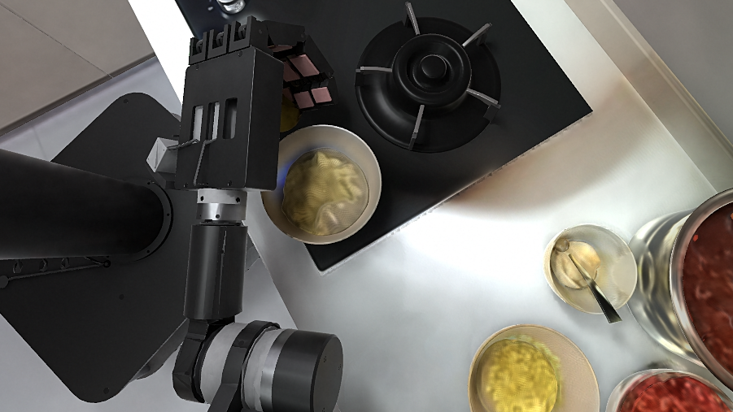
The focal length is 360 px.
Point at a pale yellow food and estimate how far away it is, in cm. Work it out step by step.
Pixel: (339, 189)
Edges: (305, 231), (344, 154)
Span in the image = sqrt((344 - 305)**2 + (231 - 154)**2) = 86 px
True span ~ 11.2 cm
Distance from the camera = focal length * true span / span in the image = 360 * 11.2 / 86 = 46.9 cm
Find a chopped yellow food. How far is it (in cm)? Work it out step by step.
Pixel: (526, 385)
Edges: (476, 383), (557, 383)
Span in the image = 557 - 476 = 81 px
True span ~ 9.2 cm
Distance from the camera = focal length * true span / span in the image = 360 * 9.2 / 81 = 40.9 cm
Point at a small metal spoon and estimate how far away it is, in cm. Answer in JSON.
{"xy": [595, 289], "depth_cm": 43.3}
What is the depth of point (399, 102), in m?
0.511
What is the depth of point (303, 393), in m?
0.276
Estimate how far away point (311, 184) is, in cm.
45.8
